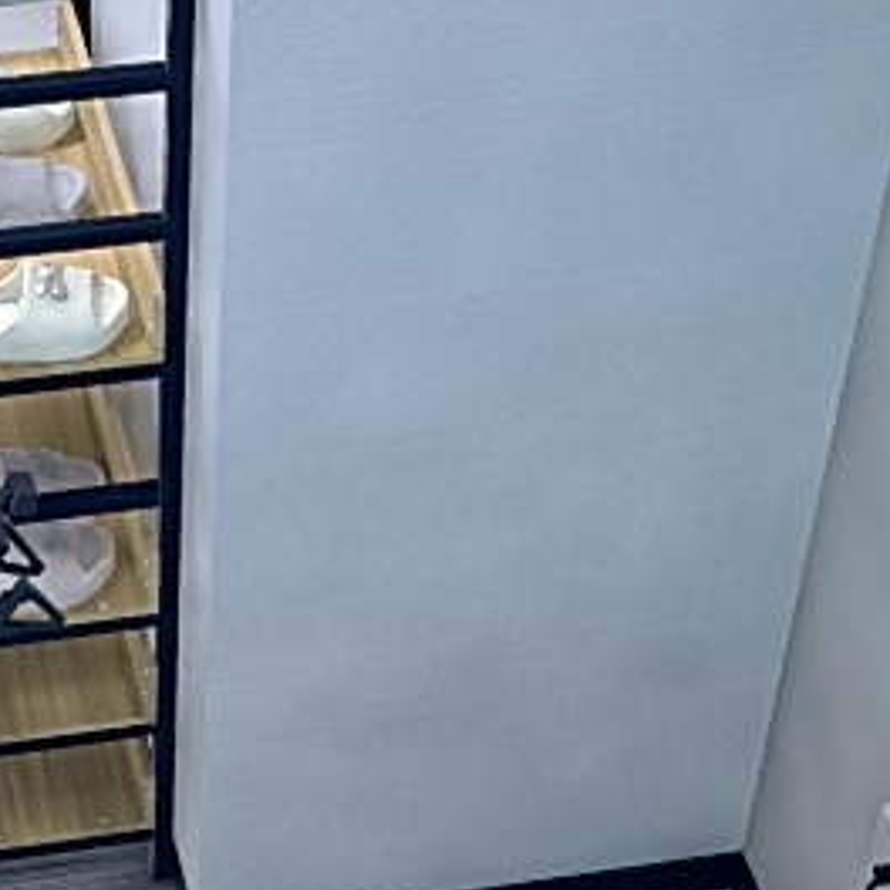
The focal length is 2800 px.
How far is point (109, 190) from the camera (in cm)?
310.9
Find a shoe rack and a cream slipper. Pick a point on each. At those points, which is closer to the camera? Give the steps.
Shoe rack: at (72, 716), depth ≈ 328.0 cm
Cream slipper: at (89, 301), depth ≈ 292.0 cm
Depths: 292.0 < 328.0
Answer: cream slipper
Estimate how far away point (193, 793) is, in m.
3.249
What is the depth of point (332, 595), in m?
3.024
